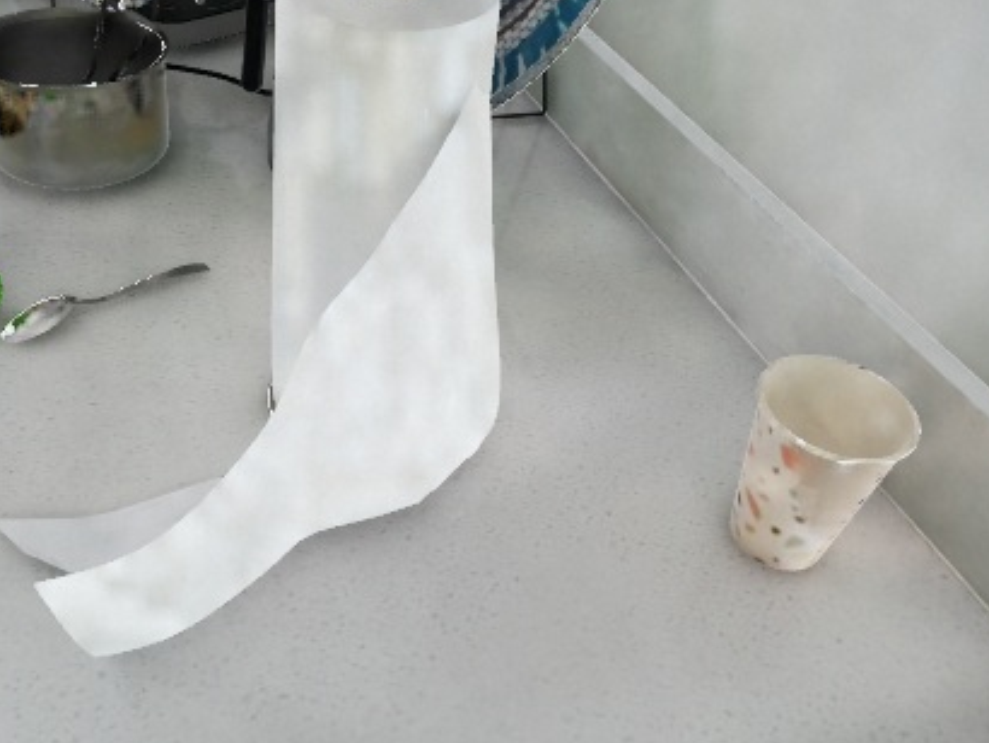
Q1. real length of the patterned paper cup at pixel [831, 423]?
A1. It comes to about 0.128 metres.

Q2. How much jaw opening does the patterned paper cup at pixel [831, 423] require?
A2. Looks like 0.076 metres.

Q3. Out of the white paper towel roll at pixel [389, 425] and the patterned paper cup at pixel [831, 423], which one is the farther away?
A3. It's the patterned paper cup.

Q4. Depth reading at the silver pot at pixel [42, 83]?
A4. I'd estimate 0.908 metres.

